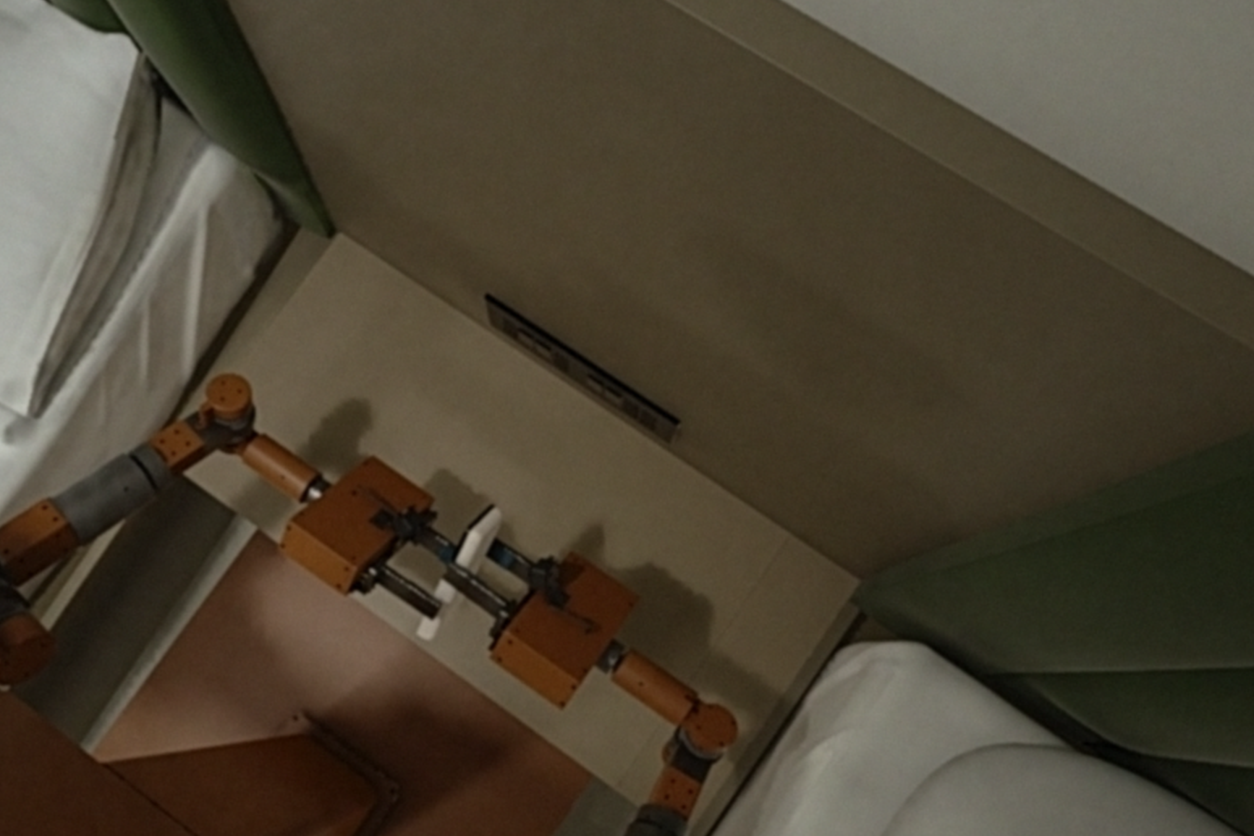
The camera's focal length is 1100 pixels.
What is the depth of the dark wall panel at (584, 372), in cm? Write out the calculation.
Actual span ≈ 26.9 cm
Edges: (485, 306), (675, 433)
Apparent span = √((675 - 485)² + (433 - 306)²) = 229 px
Depth = focal length · actual span / apparent span = 1100 · 26.9 / 229 = 129.2 cm
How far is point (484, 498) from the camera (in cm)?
138.4
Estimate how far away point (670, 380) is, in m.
1.12
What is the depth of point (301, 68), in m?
1.00
